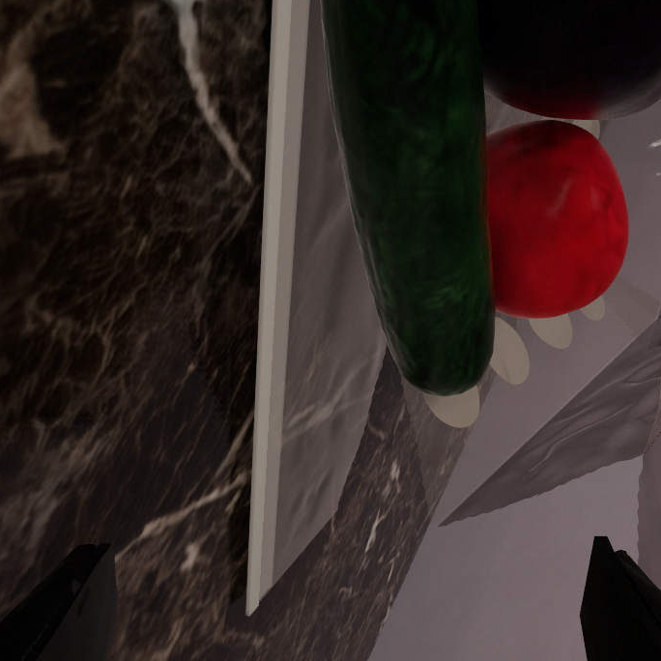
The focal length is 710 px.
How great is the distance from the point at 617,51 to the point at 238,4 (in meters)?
0.09

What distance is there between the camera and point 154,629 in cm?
19.0

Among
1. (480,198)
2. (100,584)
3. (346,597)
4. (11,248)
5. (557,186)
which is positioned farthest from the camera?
(346,597)

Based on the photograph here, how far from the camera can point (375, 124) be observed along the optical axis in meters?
0.15

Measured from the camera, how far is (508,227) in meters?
0.21

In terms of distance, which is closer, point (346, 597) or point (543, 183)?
point (543, 183)

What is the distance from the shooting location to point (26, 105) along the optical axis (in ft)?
0.36

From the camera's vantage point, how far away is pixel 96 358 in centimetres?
13.9

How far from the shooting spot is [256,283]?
7.01 inches

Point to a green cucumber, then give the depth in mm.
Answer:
(412, 155), 156 mm

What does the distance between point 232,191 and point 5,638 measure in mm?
102

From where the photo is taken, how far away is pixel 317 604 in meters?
0.29

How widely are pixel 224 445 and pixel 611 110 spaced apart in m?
0.15

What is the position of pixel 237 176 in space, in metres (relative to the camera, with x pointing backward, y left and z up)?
(-0.158, 0.021, 0.035)

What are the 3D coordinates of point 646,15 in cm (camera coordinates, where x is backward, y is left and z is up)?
(-14.9, -6.9, 6.9)

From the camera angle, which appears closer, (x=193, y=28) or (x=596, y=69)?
(x=193, y=28)

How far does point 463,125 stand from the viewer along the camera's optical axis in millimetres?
154
